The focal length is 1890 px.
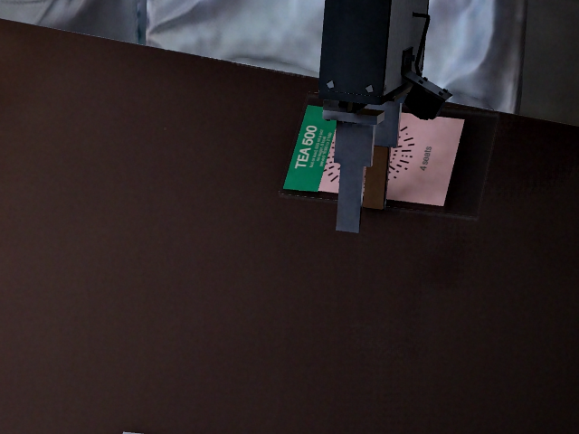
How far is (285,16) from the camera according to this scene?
6.202ft

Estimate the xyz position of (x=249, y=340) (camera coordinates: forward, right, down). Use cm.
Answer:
(132.7, -2.8, 8.7)

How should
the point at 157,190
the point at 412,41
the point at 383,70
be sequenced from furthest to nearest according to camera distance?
1. the point at 157,190
2. the point at 412,41
3. the point at 383,70

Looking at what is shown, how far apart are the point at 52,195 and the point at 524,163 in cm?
35.5

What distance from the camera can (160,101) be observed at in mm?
1482

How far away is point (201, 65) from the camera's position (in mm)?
1501

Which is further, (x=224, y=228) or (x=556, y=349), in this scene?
(x=224, y=228)

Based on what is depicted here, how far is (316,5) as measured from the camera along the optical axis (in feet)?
6.132

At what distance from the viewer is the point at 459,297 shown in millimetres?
1330

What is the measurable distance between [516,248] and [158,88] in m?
0.324

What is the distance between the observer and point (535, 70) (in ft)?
7.623

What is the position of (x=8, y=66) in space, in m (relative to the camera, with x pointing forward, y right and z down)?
(1.526, -0.226, -0.121)

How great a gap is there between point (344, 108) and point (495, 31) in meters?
0.598

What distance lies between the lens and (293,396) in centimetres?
129.3

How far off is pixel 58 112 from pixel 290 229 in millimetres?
228

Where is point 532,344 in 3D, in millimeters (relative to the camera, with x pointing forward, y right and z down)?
(1297, 166, 88)

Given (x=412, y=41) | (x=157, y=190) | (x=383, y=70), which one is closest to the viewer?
(x=383, y=70)

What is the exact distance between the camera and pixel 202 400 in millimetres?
1300

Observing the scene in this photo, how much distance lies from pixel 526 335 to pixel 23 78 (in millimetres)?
472

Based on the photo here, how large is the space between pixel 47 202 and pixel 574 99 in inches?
41.87

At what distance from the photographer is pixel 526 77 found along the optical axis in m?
2.339

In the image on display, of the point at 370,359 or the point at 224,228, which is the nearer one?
the point at 370,359
